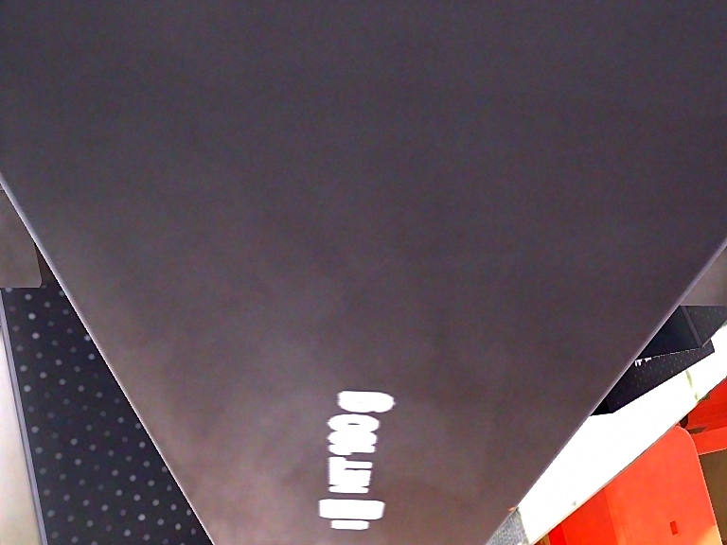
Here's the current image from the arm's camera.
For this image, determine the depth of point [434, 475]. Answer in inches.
around 4 in

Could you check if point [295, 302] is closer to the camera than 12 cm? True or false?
true

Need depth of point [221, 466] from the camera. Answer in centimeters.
around 10 cm

